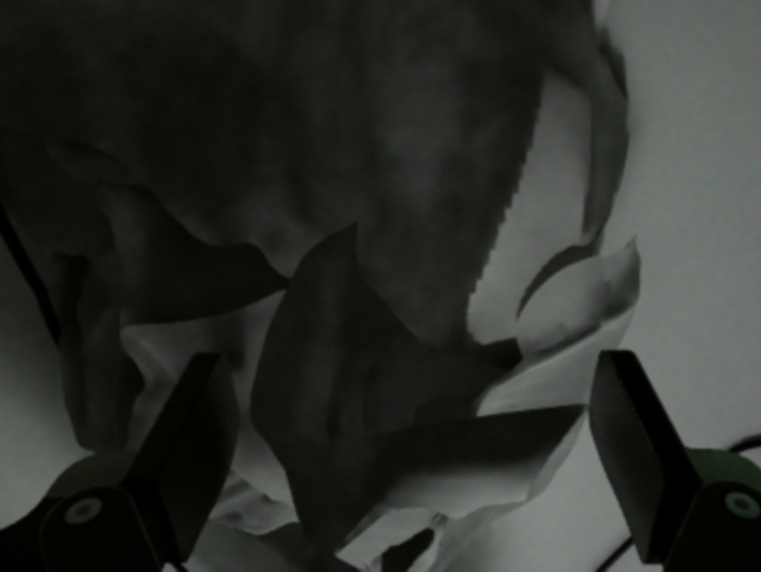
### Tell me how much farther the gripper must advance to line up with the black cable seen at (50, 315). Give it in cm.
4.2 cm forward.

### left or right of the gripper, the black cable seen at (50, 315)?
The answer is left.

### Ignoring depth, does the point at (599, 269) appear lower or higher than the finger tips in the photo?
In the photo, the point at (599, 269) appears higher than the finger tips.

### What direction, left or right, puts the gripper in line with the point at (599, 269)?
That's right.

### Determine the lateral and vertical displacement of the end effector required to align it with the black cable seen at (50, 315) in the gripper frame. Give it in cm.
You'd move 11.8 cm left and 1.4 cm down.

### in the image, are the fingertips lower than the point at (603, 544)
No.

